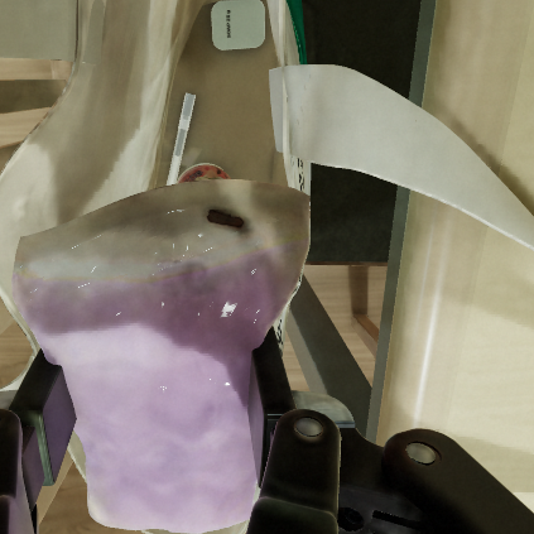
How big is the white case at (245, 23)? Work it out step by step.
True span ~ 5.2 cm
Opposite edges: (212, 25), (264, 22)
Span in pixels = sqrt((264 - 212)**2 + (25 - 22)**2) = 52 px
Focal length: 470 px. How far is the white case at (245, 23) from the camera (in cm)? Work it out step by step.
Distance from the camera = focal length * true span / span in pixels = 470 * 5.2 / 52 = 47.0 cm
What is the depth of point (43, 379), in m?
0.104
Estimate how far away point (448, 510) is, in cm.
7.1
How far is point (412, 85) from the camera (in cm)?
30.0
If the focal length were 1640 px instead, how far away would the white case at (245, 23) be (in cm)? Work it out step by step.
Distance from the camera = focal length * true span / span in pixels = 1640 * 5.2 / 52 = 164.0 cm
